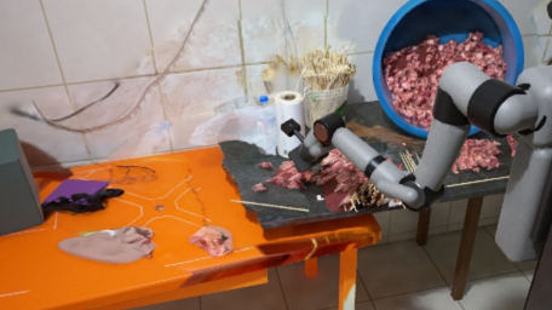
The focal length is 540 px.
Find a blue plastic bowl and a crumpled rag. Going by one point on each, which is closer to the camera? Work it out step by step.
Blue plastic bowl: at (466, 4), depth ≈ 192.2 cm
Crumpled rag: at (124, 241), depth ≈ 160.2 cm
Depths: 160.2 < 192.2
Answer: crumpled rag
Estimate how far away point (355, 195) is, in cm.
154.8
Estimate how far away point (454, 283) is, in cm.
230.2
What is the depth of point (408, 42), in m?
1.989
